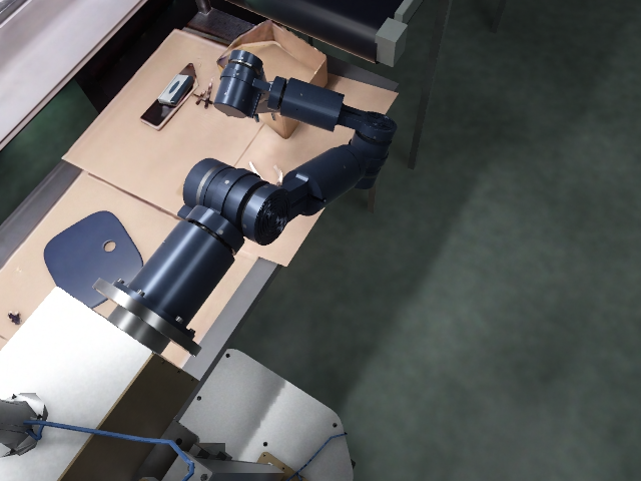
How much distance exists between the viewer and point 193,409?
141.1cm

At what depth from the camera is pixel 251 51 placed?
4.915 ft

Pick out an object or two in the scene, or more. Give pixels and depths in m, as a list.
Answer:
- small rectangular box (172, 88): 1.445 m
- dark flat slab (153, 117): 1.431 m

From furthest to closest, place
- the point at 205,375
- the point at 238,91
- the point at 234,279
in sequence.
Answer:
1. the point at 234,279
2. the point at 205,375
3. the point at 238,91

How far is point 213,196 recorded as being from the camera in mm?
755

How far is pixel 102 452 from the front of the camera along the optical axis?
1.992 ft

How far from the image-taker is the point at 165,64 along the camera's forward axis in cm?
152.5

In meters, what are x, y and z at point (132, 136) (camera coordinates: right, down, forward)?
(-0.527, -0.291, 1.418)

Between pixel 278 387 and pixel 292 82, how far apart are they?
2.842 ft

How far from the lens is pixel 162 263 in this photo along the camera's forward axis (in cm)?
70.4

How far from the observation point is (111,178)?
136.2cm

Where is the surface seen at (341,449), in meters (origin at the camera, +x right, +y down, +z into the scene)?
(0.055, 0.558, 1.349)

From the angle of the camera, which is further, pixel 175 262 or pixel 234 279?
pixel 234 279

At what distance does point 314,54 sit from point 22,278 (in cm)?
96.2

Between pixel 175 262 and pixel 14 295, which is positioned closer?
pixel 175 262

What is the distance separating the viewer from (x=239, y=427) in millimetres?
1385

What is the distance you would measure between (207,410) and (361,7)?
3.663 feet

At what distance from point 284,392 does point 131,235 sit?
595 mm
